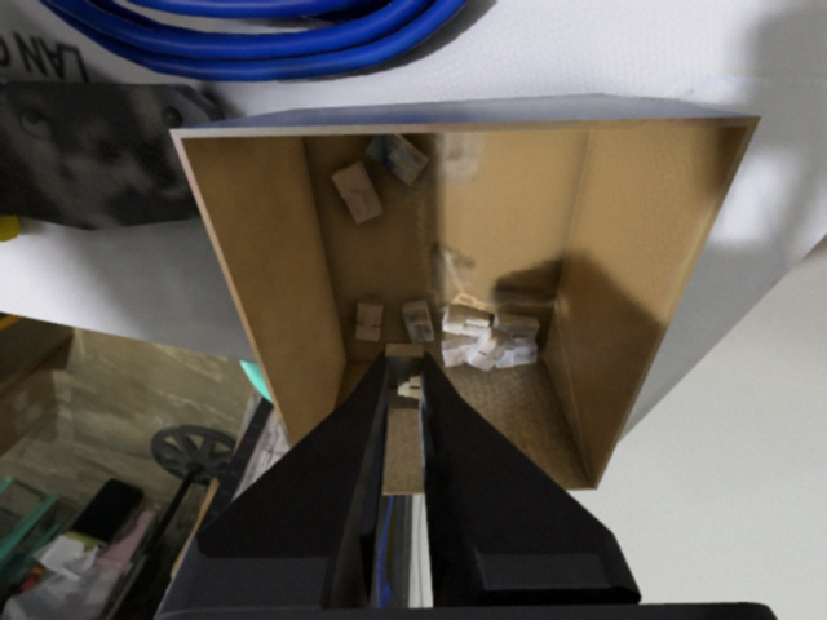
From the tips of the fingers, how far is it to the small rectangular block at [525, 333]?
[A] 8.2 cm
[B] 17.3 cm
A

